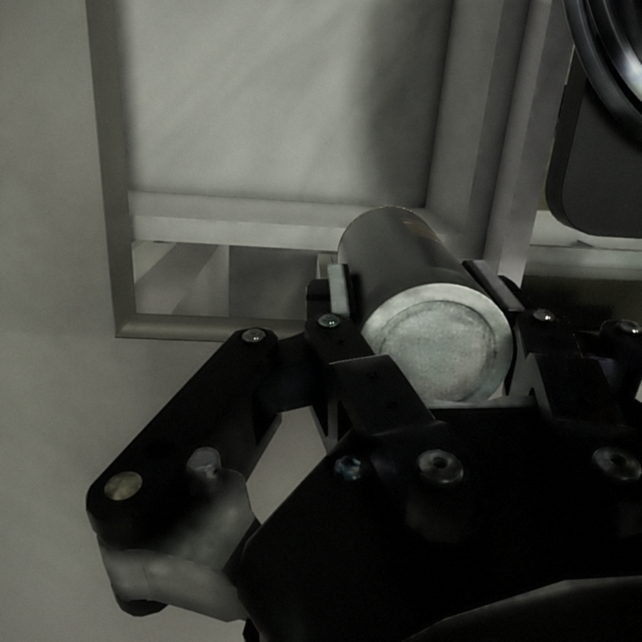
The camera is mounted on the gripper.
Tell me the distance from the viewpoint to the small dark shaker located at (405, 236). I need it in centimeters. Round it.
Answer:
Its depth is about 16 centimeters.
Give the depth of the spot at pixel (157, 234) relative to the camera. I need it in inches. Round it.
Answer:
Estimated at 13 inches.
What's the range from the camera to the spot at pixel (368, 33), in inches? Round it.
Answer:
Around 16 inches.
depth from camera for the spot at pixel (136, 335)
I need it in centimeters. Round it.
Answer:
Looks like 29 centimeters.
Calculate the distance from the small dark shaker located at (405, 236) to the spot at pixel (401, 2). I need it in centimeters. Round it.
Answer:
32 centimeters or so.
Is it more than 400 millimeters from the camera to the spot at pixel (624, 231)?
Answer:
No
